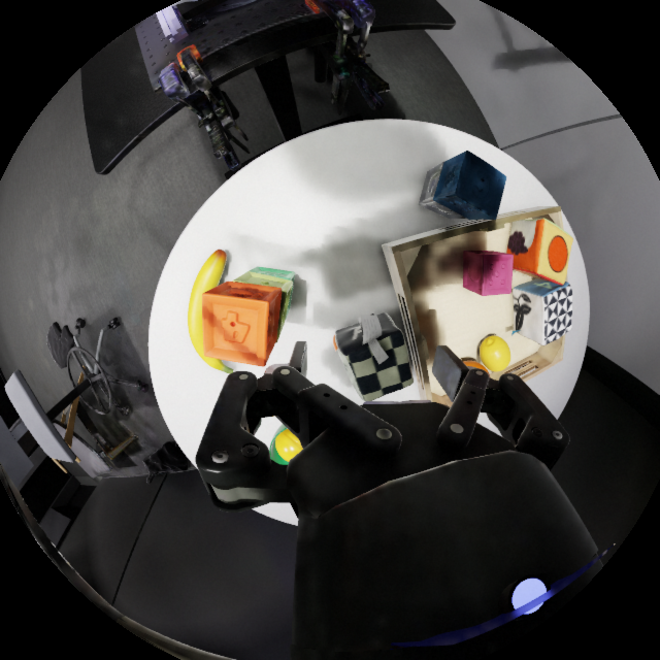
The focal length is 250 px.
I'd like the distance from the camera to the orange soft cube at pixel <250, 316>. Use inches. 7.0 in
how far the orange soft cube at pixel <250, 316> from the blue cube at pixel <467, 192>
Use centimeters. 22.9 cm
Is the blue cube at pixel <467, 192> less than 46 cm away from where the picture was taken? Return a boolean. True
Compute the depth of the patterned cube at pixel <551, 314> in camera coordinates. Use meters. 0.259 m
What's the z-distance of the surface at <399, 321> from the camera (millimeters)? 349 mm
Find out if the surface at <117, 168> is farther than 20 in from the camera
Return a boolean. True
